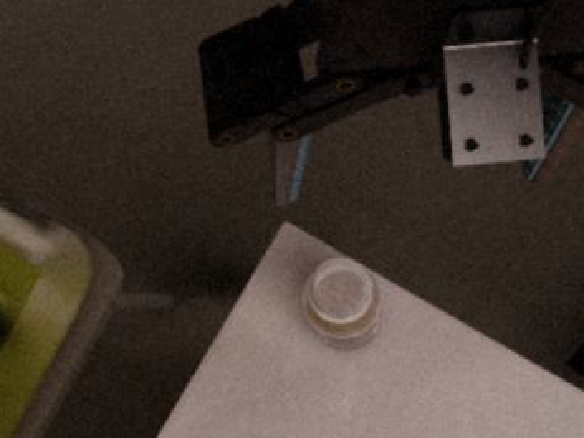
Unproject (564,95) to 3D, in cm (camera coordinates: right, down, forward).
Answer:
(8.7, -3.9, 44.8)

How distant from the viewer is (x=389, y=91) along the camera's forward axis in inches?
16.91

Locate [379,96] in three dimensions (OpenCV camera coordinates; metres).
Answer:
(0.027, -0.038, 0.432)

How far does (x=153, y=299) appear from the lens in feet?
5.827

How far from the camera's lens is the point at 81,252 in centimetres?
138.6

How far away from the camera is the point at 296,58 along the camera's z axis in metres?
0.452

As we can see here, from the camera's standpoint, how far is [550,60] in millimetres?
431

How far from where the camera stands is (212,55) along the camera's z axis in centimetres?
45.0

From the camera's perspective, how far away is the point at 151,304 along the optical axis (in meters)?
1.772

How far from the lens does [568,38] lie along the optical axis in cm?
40.9

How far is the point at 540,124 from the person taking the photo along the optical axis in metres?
0.402
